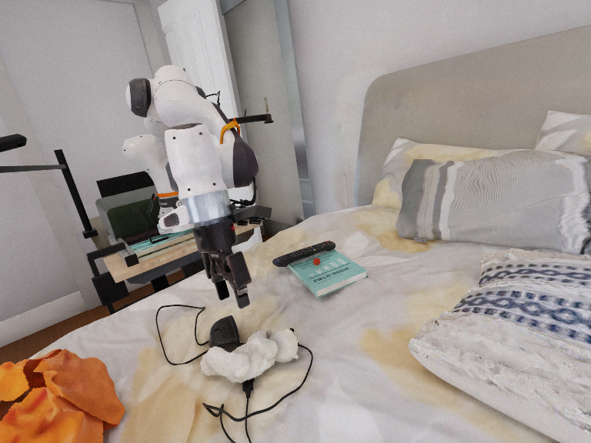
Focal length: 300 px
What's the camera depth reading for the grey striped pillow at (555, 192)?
826 millimetres
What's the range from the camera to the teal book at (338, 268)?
863 millimetres
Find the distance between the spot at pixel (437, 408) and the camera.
493 millimetres
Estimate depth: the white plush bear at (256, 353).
571 millimetres
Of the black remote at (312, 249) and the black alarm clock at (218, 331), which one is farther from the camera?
the black remote
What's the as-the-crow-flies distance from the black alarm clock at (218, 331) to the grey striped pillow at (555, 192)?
971 millimetres
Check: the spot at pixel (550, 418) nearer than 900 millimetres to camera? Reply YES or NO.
YES
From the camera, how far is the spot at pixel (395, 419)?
475 millimetres
